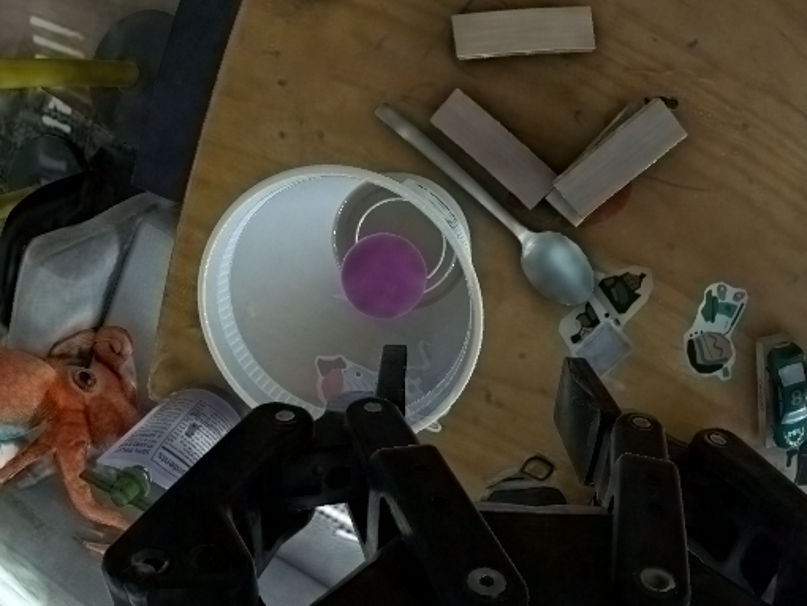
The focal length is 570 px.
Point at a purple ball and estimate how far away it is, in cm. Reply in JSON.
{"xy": [380, 271], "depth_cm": 29.9}
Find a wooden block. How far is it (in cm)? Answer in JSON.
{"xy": [564, 29], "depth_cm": 25.3}
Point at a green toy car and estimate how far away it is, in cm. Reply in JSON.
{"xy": [788, 402], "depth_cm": 28.6}
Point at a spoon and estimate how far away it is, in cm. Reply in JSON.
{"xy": [557, 263], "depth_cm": 32.0}
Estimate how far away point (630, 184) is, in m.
0.293
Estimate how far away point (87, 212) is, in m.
1.233
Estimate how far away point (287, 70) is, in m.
0.310
